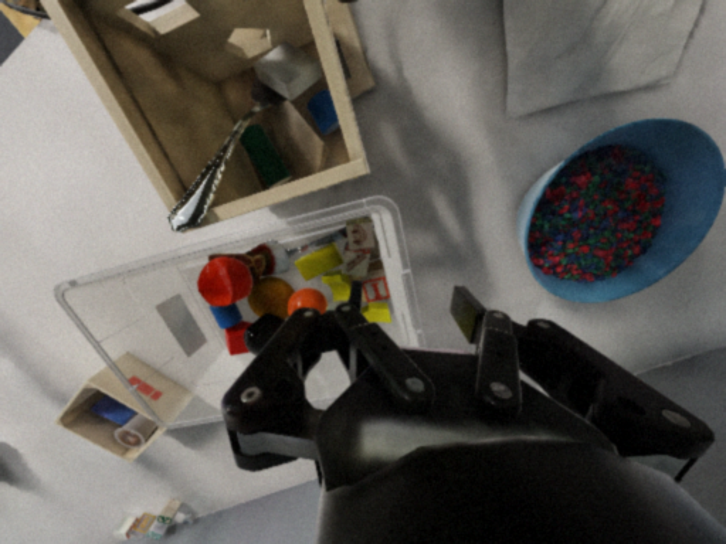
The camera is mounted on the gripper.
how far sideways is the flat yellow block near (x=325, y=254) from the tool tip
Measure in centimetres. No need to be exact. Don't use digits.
eight centimetres to the left
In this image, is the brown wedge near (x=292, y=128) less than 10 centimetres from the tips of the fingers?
no
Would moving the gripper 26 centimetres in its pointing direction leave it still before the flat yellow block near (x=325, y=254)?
no
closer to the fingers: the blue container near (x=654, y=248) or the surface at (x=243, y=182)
the surface at (x=243, y=182)
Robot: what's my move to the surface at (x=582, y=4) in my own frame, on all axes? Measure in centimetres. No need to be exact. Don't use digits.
seventeen centimetres to the right, twenty-three centimetres up and fourteen centimetres forward
